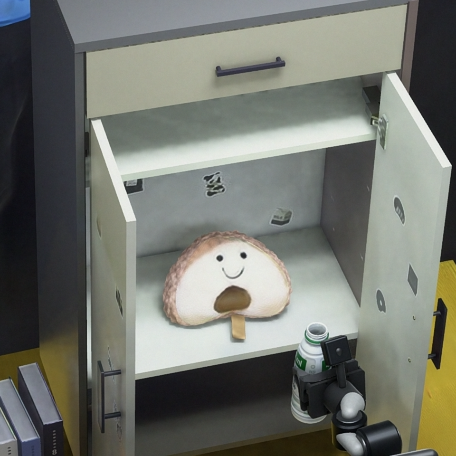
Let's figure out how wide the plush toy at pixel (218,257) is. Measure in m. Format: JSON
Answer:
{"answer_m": 0.15}
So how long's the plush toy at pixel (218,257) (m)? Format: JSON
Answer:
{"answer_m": 0.21}
